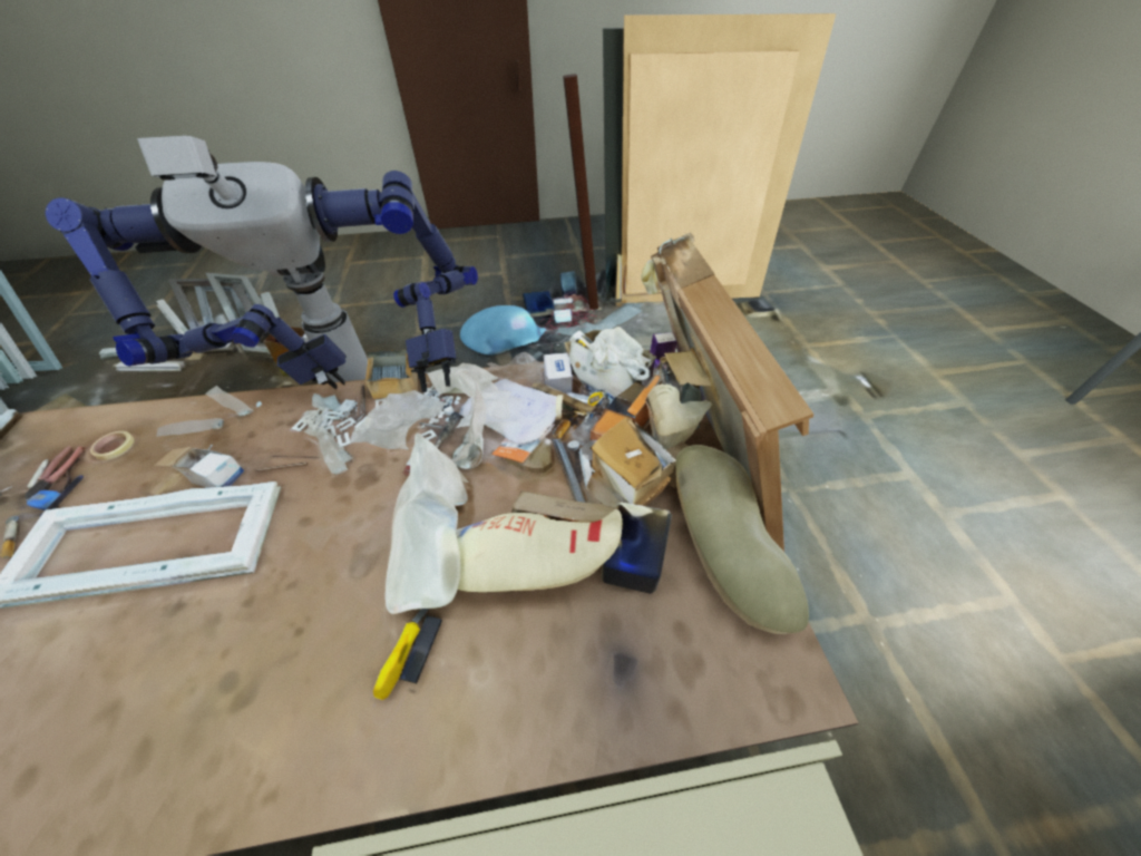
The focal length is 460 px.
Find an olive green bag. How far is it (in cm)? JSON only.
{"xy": [718, 494], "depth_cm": 103.8}
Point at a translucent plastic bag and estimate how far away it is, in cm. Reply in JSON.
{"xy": [393, 418], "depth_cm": 141.3}
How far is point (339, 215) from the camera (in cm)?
127.2
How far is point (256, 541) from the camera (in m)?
1.122
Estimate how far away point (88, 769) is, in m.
0.844
